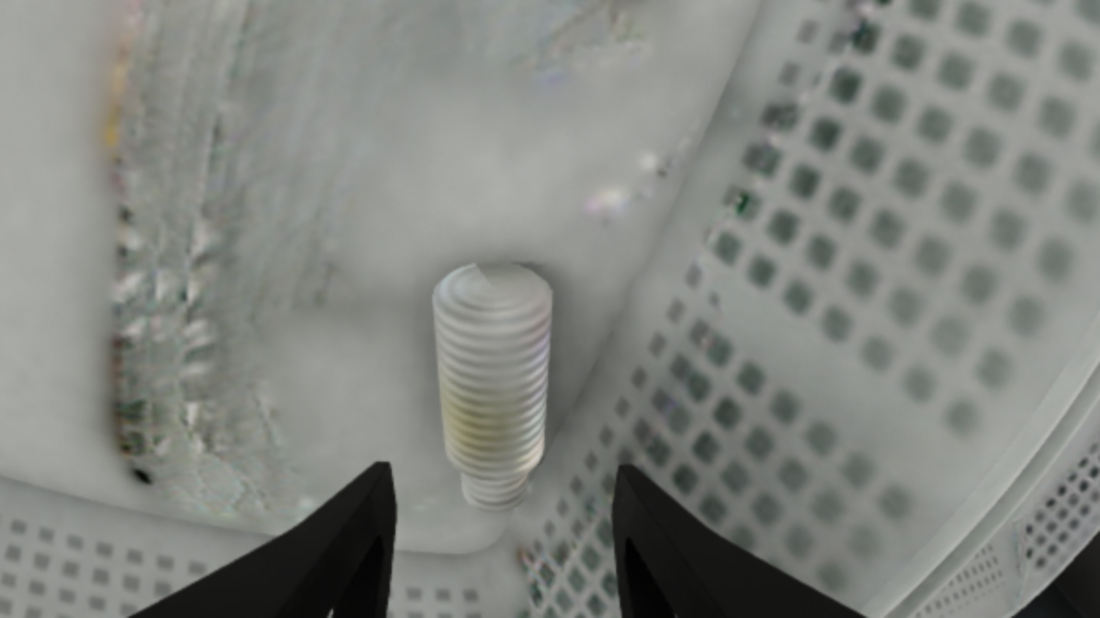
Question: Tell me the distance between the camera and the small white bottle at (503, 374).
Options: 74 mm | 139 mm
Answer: 139 mm

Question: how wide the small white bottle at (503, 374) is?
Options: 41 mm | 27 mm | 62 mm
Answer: 27 mm

